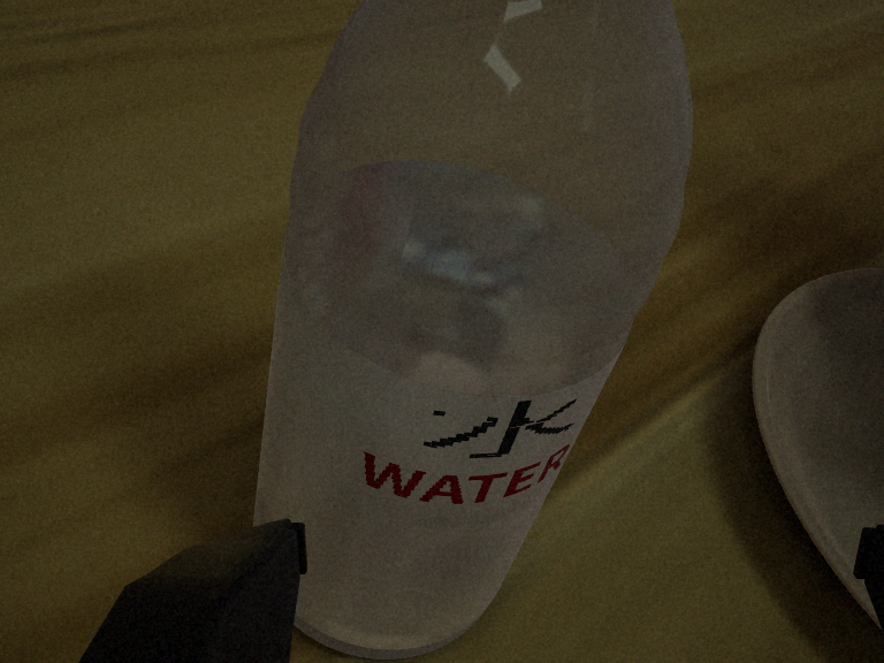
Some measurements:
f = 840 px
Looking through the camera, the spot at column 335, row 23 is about 40.1 cm away.
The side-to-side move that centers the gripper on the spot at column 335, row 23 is 6.4 cm left.
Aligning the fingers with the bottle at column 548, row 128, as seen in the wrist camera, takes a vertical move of 3.5 cm up.
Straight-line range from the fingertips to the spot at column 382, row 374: 4.9 cm.
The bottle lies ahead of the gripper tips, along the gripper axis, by 3.3 cm.
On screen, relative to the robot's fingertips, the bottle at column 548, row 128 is higher.
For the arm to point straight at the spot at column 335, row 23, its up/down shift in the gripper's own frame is 4.6 cm up.
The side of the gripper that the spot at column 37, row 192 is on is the left.
